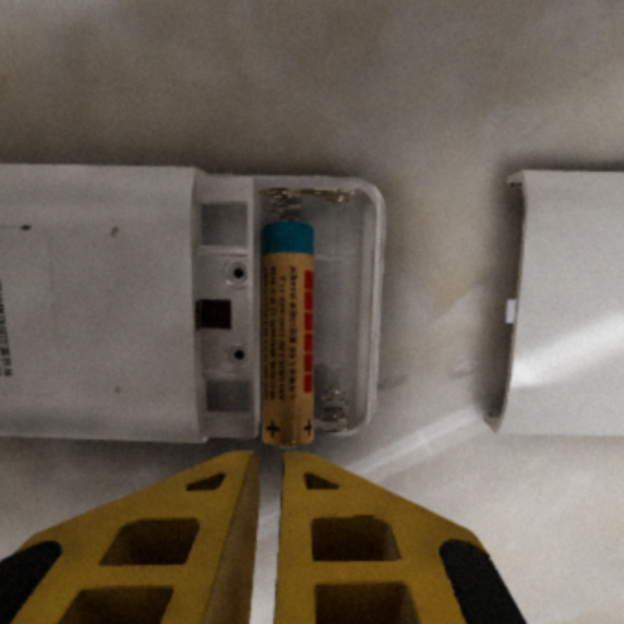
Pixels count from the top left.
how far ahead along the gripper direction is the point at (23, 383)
about 0.015 meters

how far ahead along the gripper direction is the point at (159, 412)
about 0.012 meters

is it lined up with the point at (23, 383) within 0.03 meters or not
no

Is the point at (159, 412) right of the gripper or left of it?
left

